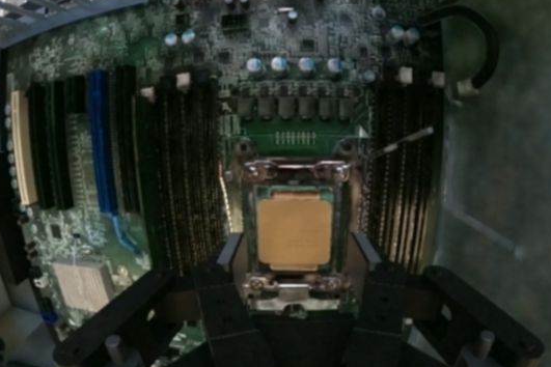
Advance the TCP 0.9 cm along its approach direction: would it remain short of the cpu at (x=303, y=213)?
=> Yes.
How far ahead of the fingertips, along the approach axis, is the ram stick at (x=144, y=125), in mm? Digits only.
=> 8
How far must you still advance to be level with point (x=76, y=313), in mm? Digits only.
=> 29
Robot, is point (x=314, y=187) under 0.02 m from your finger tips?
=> No.
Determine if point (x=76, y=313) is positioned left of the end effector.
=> Yes.
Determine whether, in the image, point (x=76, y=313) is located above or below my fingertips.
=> Below.
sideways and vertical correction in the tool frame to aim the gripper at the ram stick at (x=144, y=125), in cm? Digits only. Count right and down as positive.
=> (-8.0, -6.5)
